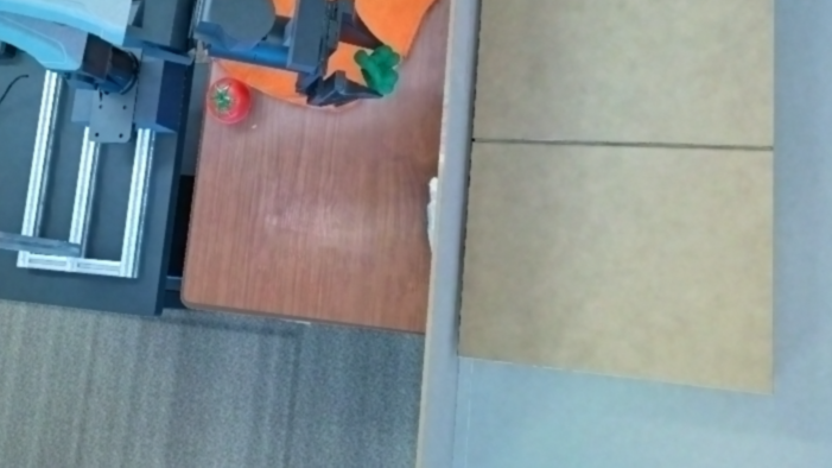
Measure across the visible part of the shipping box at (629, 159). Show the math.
Actual span ≈ 32.0 cm
Edge pixels: (471, 159), (773, 160)
Apparent span = sqrt((773 - 471)^2 + (160 - 159)^2) = 302 px
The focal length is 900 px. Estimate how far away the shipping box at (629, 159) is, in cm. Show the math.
Depth = focal length * actual span / apparent span = 900 * 32.0 / 302 = 95.4 cm
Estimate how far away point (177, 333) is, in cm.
199.0
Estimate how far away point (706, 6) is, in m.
1.01
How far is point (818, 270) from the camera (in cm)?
100.4
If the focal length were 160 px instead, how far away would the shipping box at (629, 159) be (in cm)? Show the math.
Depth = focal length * actual span / apparent span = 160 * 32.0 / 302 = 17.0 cm
